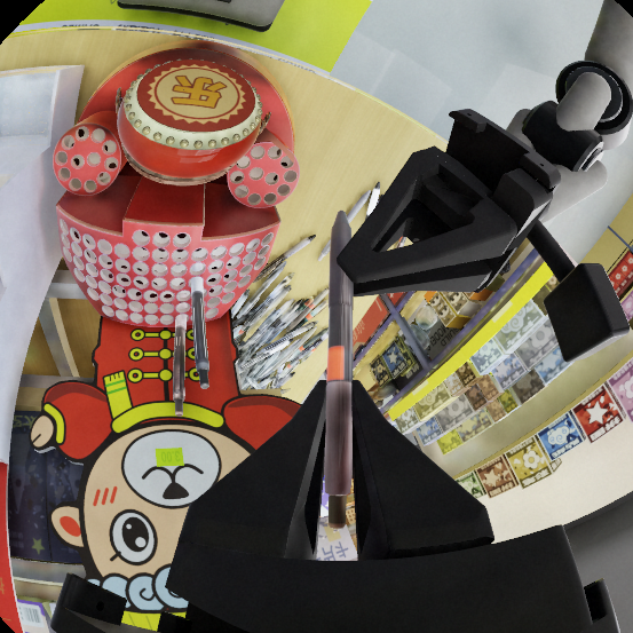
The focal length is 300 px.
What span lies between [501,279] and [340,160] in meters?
1.005

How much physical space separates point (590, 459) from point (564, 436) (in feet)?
0.858

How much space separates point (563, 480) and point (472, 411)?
0.723m

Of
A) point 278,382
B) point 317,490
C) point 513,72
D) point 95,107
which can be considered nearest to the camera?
point 317,490

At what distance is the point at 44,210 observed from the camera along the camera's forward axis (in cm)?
20.8

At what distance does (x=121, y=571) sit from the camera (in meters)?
0.115

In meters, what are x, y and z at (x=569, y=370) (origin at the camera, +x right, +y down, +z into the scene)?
(1.197, 0.241, 1.052)

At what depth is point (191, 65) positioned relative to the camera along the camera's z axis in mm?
170

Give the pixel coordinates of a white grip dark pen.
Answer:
(197,295)

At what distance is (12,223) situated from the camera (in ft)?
0.487

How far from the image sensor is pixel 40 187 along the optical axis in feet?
0.612

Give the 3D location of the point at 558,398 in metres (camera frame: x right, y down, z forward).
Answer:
(1.169, 0.387, 1.086)

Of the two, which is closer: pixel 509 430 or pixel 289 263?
pixel 289 263

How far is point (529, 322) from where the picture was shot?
0.813 m

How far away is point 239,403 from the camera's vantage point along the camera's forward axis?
246 mm

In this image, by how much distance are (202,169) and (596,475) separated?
5.684 ft

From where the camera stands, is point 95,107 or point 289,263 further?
point 289,263

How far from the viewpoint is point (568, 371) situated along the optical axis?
1.057 m
